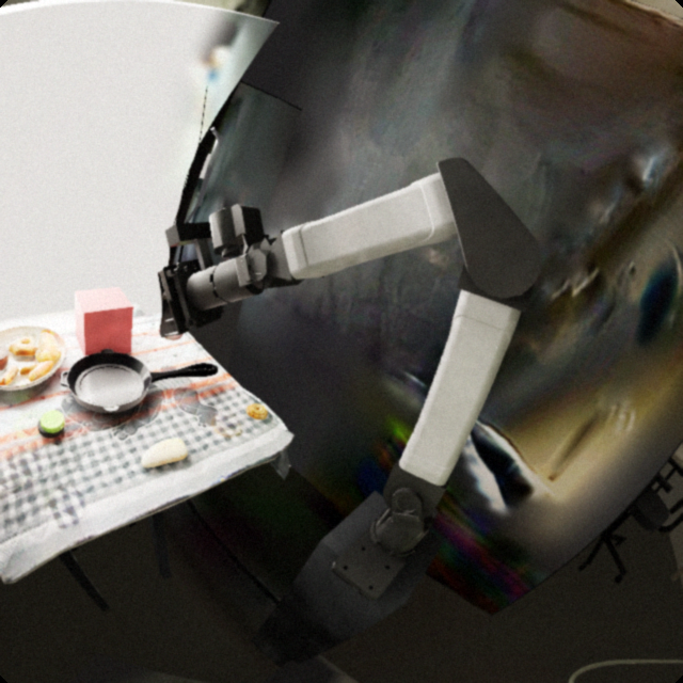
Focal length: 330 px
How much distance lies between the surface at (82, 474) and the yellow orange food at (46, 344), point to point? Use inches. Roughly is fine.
~11 inches
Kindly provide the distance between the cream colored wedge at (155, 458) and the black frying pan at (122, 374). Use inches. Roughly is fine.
I'd say 8 inches.
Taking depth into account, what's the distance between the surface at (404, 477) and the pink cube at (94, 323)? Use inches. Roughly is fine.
Estimated: 22 inches.
